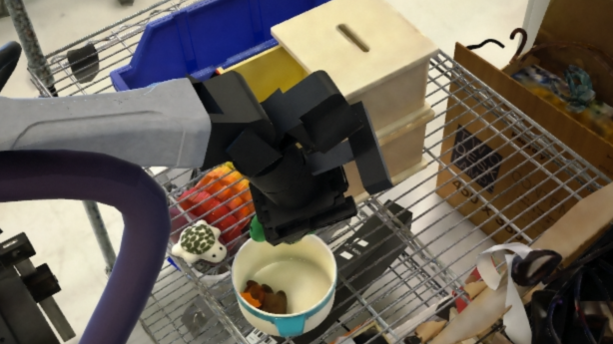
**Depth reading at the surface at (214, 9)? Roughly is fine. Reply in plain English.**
Maybe 47 inches.

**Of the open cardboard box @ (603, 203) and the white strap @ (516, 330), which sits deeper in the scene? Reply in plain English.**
The open cardboard box is more distant.

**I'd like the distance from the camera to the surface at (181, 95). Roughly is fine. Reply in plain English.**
Somewhere near 27 inches.

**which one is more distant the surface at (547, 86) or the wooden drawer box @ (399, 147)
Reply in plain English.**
That would be the surface at (547, 86).

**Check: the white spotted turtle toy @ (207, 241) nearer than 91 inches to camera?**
Yes.

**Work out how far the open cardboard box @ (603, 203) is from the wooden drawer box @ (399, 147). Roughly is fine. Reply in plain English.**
Just about 11 inches.

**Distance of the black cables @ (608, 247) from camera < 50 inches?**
Yes.

